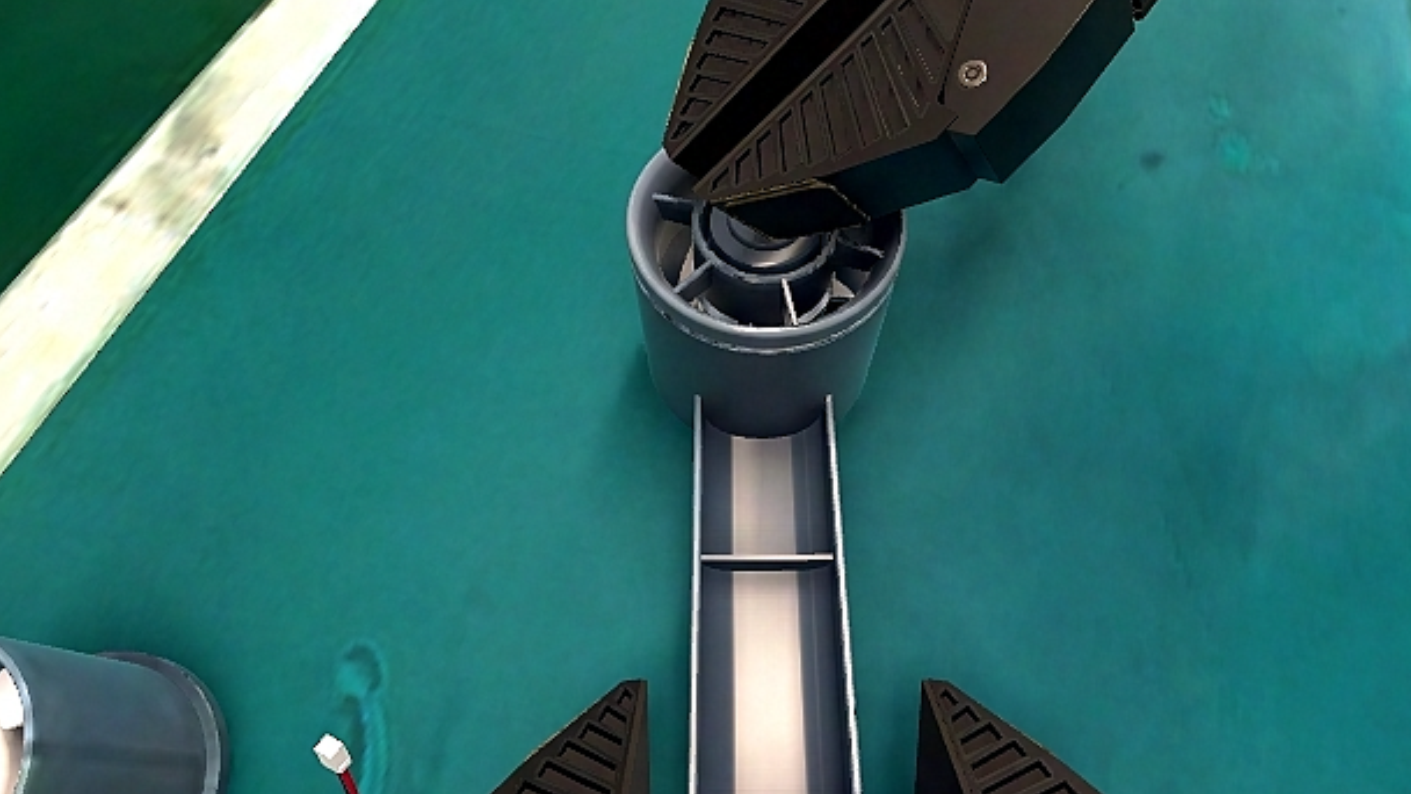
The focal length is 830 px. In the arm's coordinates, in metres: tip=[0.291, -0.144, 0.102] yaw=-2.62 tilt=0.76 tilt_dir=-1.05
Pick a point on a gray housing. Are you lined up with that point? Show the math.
Gray housing: at (764, 588)
Spot straight below the gripper: (775, 747)
Gap right in the picture ≈ -0.002 m
Gap up in the picture ≈ 0.032 m
Picture right, in the arm's axes = (cos(yaw), sin(yaw)) = (cos(-2.62), sin(-2.62)) = (-0.867, -0.498)
Picture up, in the arm's axes = (-sin(yaw), cos(yaw)) = (0.498, -0.867)
Move = gap right * picture right + gap up * picture up = -0.002 * (-0.867, -0.498) + 0.032 * (0.498, -0.867) = (0.018, -0.027) m
Target = tip + move = (0.291, -0.144) + (0.018, -0.027) = (0.309, -0.171) m
Length of the move = sqrt(0.018^2 + (-0.027)^2) = 0.032 m
Lined up (within 0.02 m)? 0.032 >= 0.02, so no
